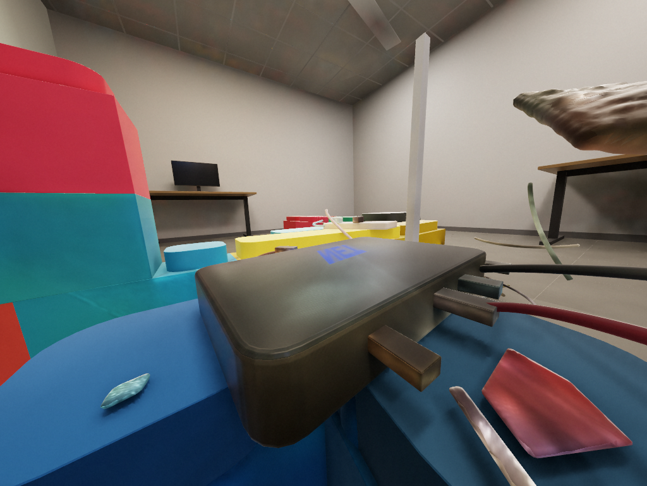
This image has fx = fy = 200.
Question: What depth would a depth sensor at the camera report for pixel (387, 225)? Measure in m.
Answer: about 0.645 meters

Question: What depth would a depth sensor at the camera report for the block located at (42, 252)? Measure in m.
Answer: about 0.288 meters

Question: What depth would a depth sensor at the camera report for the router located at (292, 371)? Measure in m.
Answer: about 0.058 meters

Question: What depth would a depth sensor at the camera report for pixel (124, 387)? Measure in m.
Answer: about 0.081 meters

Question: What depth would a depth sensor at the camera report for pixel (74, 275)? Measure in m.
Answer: about 0.307 meters

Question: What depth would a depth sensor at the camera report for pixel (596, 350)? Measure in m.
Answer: about 0.098 meters

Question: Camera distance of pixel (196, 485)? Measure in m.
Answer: about 0.082 meters

